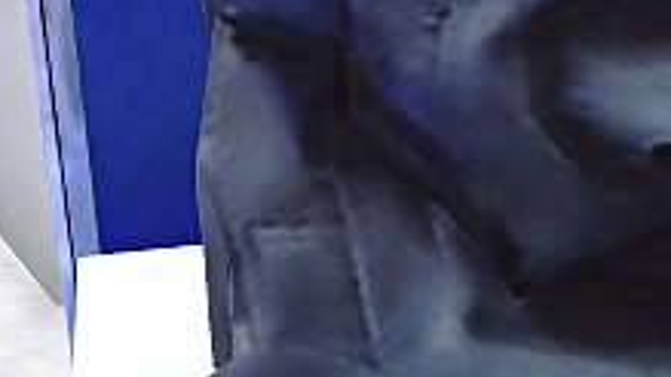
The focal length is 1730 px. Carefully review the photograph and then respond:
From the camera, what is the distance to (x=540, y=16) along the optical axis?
16.75 inches

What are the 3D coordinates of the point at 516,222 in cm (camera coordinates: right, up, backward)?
(4.3, -0.8, -40.6)

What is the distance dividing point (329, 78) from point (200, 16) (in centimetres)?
18.3

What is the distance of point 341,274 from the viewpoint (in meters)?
0.430

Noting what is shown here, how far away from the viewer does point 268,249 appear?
44.1 centimetres

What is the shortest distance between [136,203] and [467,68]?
0.863 ft

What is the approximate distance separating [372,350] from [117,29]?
0.779ft

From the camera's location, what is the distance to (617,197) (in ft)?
1.333

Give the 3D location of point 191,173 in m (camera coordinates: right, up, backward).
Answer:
(-0.053, 0.006, -0.649)

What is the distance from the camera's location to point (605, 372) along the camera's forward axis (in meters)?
0.408

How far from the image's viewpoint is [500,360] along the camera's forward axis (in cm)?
40.8

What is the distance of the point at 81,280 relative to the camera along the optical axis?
0.619m

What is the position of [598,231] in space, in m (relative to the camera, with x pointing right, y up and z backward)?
(0.062, -0.010, -0.406)

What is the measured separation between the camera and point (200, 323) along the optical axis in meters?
0.583

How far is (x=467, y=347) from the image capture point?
1.343 feet

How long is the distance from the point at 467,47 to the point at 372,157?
4.8 cm
